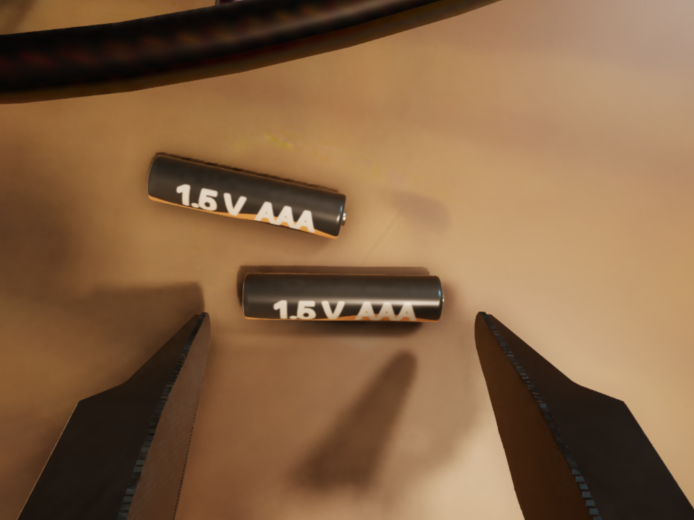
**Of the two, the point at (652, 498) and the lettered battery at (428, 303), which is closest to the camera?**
The point at (652, 498).

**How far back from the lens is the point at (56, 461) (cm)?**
7.6 cm.

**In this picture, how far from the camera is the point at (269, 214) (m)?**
0.126 m.

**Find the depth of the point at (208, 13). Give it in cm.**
3.9 cm.

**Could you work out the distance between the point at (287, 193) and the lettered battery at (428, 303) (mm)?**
39 mm.

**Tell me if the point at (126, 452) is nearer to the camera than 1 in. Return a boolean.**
False

